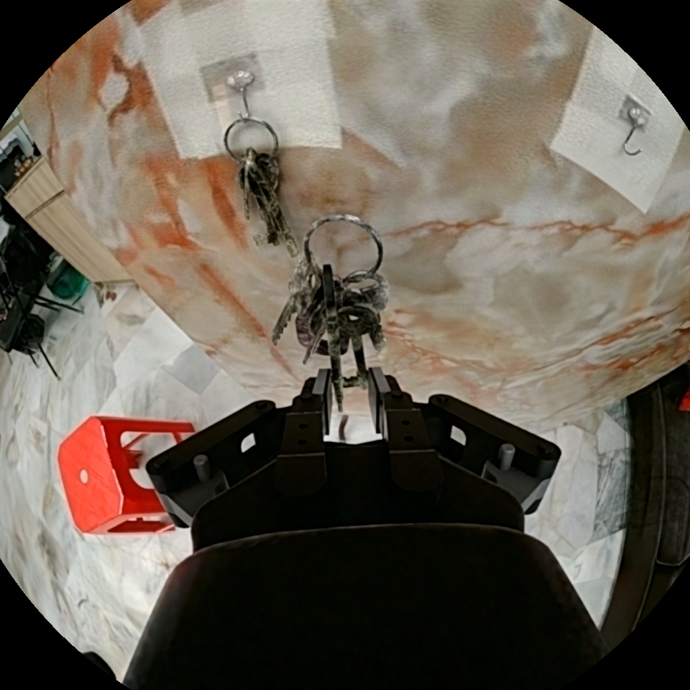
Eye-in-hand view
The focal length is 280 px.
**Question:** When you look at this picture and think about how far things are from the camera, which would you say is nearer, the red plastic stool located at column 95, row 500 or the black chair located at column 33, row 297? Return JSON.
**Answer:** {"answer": "red plastic stool"}

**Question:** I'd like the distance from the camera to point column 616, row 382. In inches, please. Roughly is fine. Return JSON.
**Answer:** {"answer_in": 14}

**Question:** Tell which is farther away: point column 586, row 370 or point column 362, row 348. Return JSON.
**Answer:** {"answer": "point column 586, row 370"}

